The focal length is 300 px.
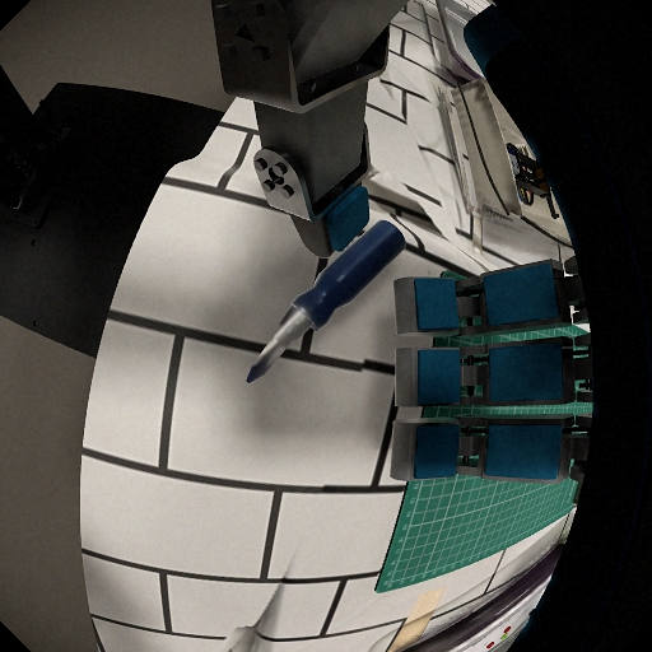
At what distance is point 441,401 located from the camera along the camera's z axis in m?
0.113

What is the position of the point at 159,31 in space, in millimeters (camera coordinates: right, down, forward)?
(-715, -1269, 710)

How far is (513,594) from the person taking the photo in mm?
190

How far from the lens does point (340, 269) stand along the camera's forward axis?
0.128m

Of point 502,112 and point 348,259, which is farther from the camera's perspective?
point 502,112

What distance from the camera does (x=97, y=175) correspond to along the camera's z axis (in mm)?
394

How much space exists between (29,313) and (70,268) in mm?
119

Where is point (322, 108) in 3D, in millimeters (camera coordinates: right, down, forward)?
(-1, -52, 60)

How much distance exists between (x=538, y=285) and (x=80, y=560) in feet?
4.583

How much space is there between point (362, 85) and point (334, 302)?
0.085 meters

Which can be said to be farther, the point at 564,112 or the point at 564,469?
the point at 564,469

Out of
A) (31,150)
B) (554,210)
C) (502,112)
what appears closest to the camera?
(502,112)

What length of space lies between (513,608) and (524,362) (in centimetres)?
28.9

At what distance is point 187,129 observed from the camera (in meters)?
0.451

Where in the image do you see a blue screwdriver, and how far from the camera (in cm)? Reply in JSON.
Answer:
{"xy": [367, 266], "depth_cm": 13.0}

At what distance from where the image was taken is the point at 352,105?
0.068 metres

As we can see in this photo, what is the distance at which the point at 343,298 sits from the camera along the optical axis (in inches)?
5.08

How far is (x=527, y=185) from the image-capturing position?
23.7 centimetres
